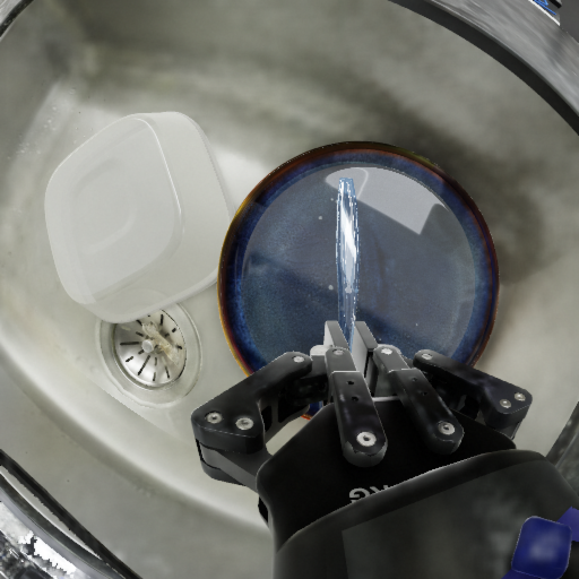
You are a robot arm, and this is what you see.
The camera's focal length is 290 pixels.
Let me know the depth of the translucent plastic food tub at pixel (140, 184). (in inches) 6.7in
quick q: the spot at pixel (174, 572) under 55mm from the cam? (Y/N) N
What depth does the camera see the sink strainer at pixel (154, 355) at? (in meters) 0.262m
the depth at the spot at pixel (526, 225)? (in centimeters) 17.9cm
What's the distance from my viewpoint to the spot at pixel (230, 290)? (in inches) 8.0in
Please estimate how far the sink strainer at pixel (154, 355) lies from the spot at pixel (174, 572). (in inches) 8.3in
